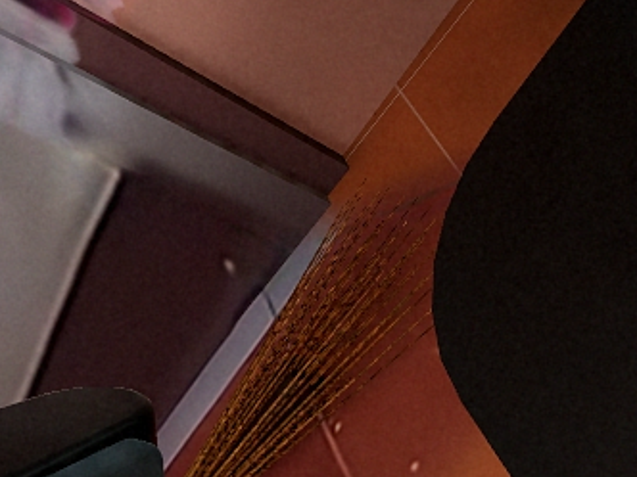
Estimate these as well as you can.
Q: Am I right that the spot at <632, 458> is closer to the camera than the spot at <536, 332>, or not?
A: yes
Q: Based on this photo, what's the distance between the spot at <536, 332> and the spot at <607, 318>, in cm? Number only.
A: 2.7
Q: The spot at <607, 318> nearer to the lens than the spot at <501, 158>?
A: yes
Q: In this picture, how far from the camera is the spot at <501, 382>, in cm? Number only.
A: 25.7
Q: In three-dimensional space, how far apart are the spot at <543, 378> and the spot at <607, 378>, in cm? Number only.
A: 2.4
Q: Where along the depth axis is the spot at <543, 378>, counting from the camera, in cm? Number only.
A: 24.4
